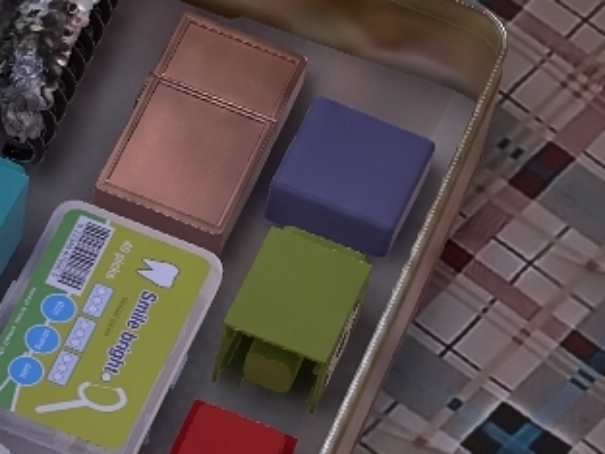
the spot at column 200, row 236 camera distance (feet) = 4
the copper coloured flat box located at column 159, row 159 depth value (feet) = 4
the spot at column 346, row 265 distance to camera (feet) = 4
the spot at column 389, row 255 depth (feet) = 4
